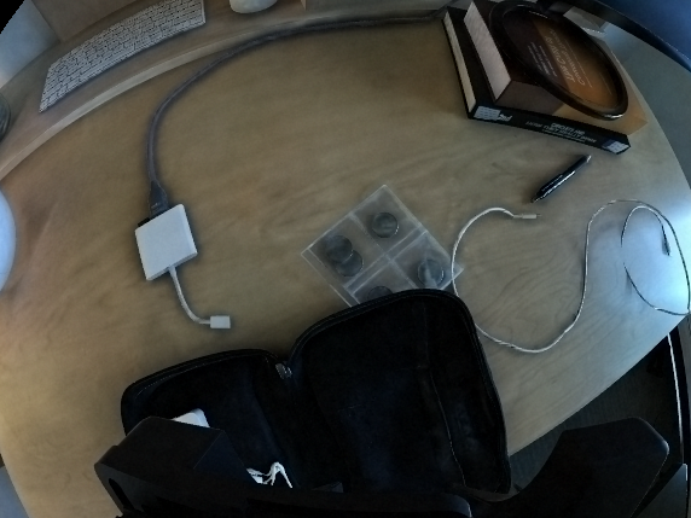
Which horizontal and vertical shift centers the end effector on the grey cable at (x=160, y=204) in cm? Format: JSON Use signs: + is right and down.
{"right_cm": -21.9, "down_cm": -14.5}

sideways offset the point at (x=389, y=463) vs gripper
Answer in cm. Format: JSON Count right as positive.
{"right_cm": -0.4}

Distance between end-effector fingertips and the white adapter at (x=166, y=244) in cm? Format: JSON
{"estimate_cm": 26.8}

